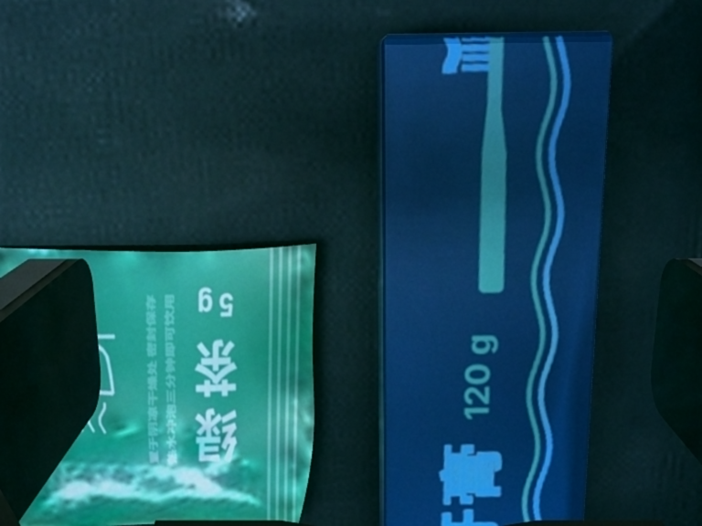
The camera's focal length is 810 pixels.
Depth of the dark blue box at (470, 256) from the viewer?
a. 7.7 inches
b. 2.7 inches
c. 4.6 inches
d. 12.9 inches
a
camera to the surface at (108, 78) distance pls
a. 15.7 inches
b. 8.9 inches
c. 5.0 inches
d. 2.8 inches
b
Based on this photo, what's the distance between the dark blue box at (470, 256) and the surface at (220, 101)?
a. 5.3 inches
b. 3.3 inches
b
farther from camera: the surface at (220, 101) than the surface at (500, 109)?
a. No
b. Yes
b
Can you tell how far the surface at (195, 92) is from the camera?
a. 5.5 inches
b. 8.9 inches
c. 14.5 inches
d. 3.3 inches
b
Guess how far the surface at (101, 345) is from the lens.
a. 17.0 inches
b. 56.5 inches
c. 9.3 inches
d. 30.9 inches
c
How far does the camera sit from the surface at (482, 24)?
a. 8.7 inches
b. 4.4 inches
a
